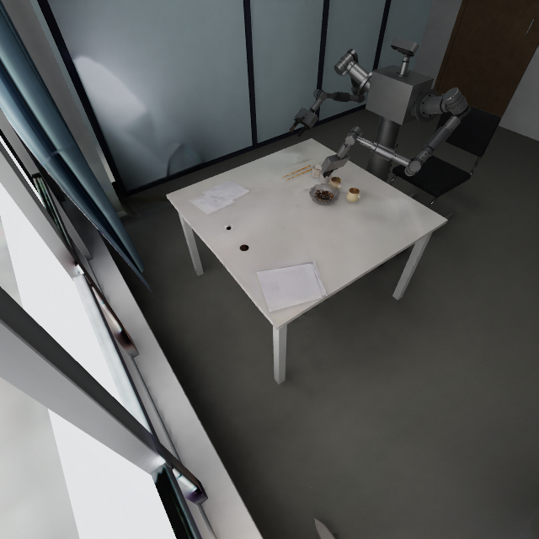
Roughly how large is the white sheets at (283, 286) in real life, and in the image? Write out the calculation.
Physical span ≈ 27.5 cm
Edges: (263, 292), (317, 277)
Apparent span = √((317 - 263)² + (292 - 277)²) = 56 px
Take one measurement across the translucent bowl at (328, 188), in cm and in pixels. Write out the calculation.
Physical span ≈ 18.0 cm
Edges: (309, 194), (339, 194)
Apparent span = 339 - 309 = 30 px
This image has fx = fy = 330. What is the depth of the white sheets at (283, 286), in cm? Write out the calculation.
Depth = focal length · physical span / apparent span = 330 · 27.5 / 56 = 162.1 cm
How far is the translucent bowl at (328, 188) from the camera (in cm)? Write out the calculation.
Depth = focal length · physical span / apparent span = 330 · 18.0 / 30 = 198.0 cm
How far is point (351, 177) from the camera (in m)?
2.172
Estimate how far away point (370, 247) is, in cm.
174.1
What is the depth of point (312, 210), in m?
1.950
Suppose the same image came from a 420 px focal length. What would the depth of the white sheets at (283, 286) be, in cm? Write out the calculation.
Depth = focal length · physical span / apparent span = 420 · 27.5 / 56 = 206.2 cm
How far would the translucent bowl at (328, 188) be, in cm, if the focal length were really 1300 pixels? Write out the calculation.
Depth = focal length · physical span / apparent span = 1300 · 18.0 / 30 = 780.0 cm
